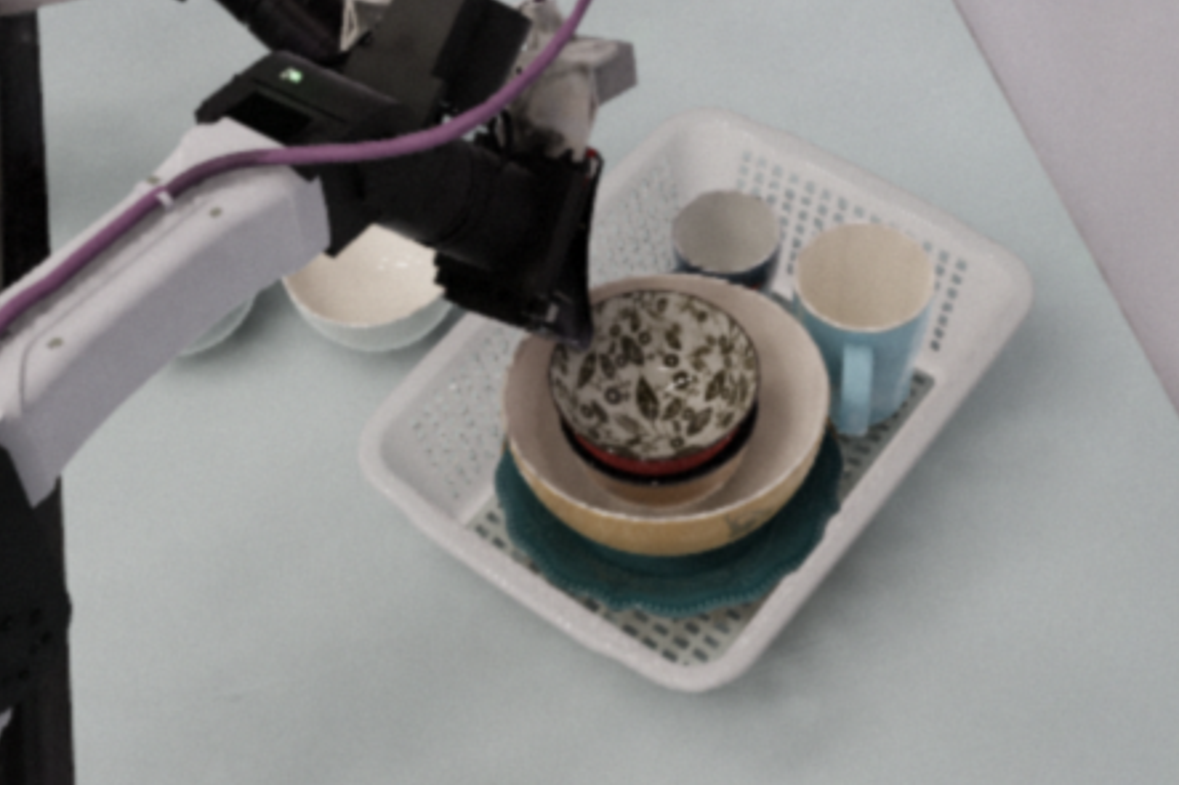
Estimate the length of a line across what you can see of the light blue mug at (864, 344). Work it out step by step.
Real size ≈ 12.8 cm
Opposite edges: (864, 220), (864, 433)
Size in the image = 433 - 220 = 213 px
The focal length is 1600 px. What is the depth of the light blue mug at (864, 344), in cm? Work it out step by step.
Depth = focal length * real size / size in the image = 1600 * 12.8 / 213 = 96.2 cm
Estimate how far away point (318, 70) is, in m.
0.703
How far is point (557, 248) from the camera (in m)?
0.830
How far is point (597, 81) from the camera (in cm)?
82.9
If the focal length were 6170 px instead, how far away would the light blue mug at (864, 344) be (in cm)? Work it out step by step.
Depth = focal length * real size / size in the image = 6170 * 12.8 / 213 = 370.8 cm
